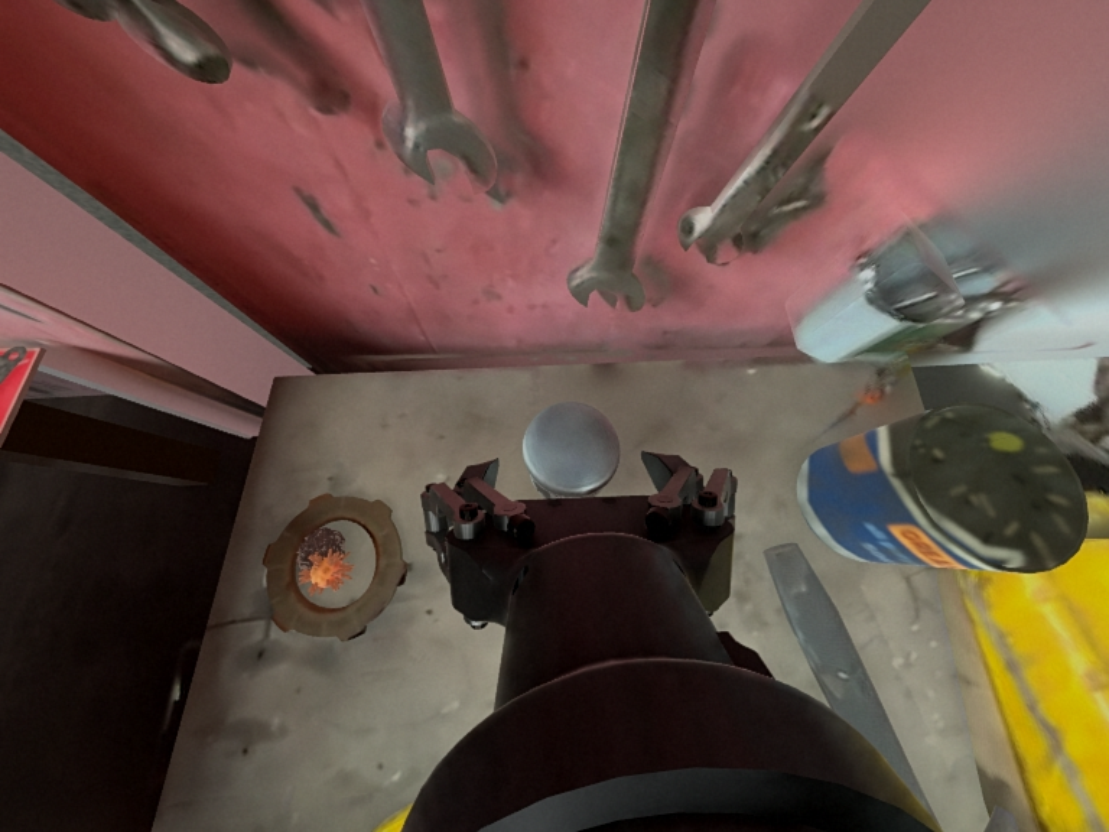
estimated width of the clutch friction plate: 0.102 meters
the blue grease can distance from lens: 0.189 meters
Distance (the spiky scrubber at x=325, y=575, the clutch friction plate at x=316, y=516): 0.048 meters
